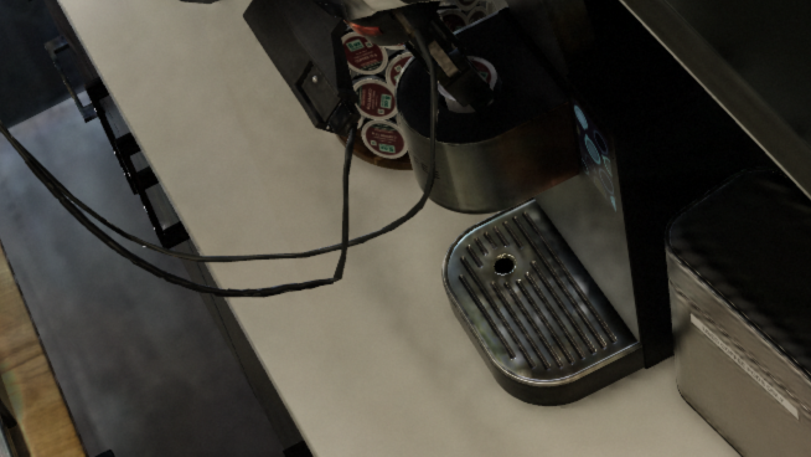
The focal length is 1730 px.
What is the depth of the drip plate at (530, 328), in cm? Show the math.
Physical span ≈ 12.3 cm
Edges: (478, 342), (583, 266)
Apparent span = √((583 − 478)² + (342 − 266)²) = 130 px
Depth = focal length × physical span ÷ apparent span = 1730 × 12.3 ÷ 130 = 163.7 cm
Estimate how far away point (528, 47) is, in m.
1.450
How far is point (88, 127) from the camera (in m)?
3.171
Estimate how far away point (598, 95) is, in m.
1.355
